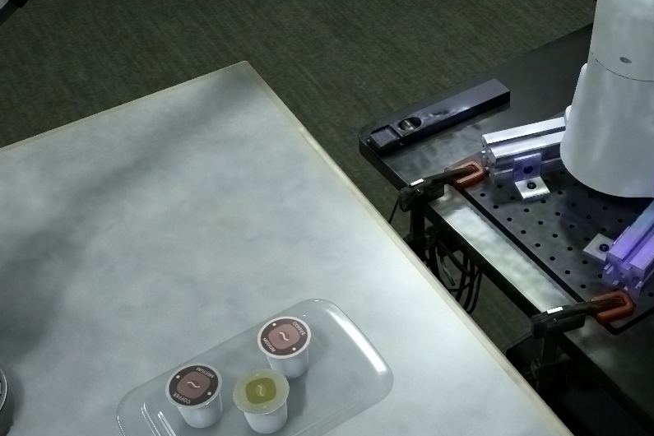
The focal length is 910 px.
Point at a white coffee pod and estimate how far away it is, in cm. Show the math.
Pixel: (187, 384)
Opposite edges: (193, 363), (193, 426)
Size in the image = 426 - 363 = 63 px
Actual size ≈ 5.9 cm
Depth = focal length · actual size / size in the image = 910 · 5.9 / 63 = 85.2 cm
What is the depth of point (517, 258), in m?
1.021
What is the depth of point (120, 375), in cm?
89.4
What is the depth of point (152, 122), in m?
1.153
